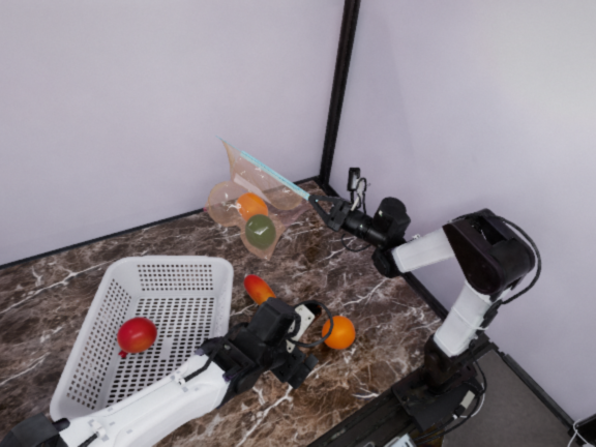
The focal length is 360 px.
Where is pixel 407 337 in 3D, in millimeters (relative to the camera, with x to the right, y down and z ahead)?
(274, 285, 860)

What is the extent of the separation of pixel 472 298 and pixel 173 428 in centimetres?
46.7

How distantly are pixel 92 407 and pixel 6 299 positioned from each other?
0.353m

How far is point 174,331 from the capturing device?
835 mm

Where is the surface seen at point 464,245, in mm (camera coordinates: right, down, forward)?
(256, 35, 524)

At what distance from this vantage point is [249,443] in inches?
27.17

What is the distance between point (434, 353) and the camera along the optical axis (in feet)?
2.242

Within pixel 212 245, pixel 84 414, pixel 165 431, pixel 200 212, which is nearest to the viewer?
pixel 165 431

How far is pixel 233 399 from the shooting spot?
744 mm

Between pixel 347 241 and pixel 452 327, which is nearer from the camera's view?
pixel 452 327

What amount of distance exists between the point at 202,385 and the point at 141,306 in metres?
0.496

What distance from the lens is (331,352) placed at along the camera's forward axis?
825mm

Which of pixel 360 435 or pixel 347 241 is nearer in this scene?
pixel 360 435

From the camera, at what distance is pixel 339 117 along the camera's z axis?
115.3cm

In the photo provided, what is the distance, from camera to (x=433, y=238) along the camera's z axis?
2.005 feet

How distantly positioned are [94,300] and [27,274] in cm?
28.8

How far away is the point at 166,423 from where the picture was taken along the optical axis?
0.411 meters
